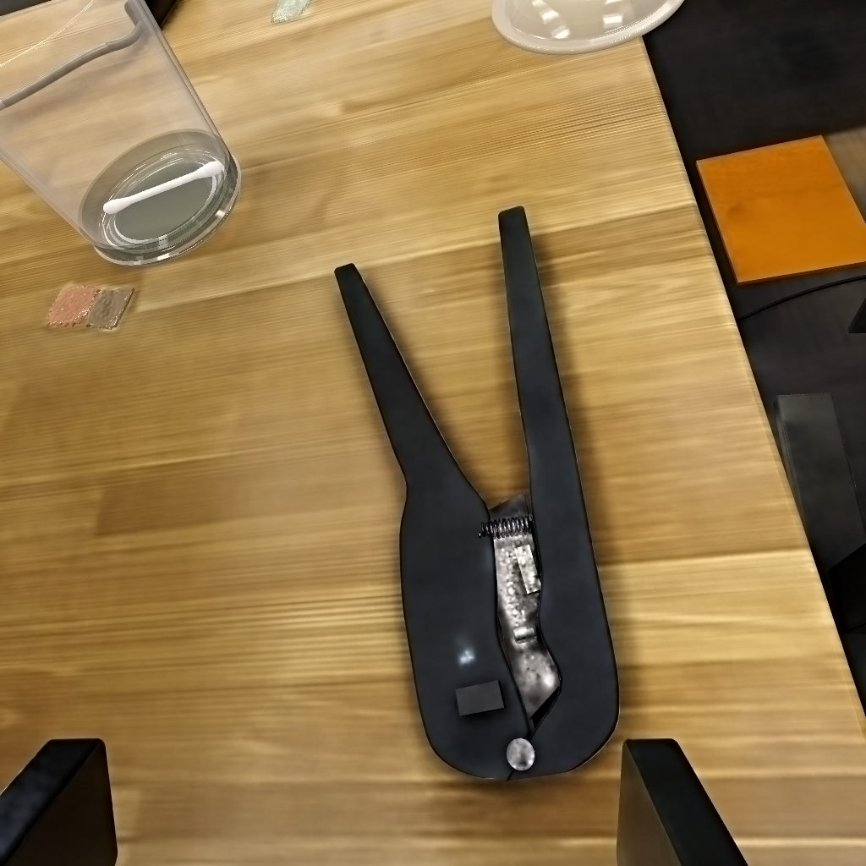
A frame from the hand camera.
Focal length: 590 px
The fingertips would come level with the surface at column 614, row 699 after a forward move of 5 centimeters.
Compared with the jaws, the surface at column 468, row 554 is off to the right.
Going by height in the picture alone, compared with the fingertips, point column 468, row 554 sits higher.
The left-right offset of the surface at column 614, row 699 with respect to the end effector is 5 centimeters to the right.
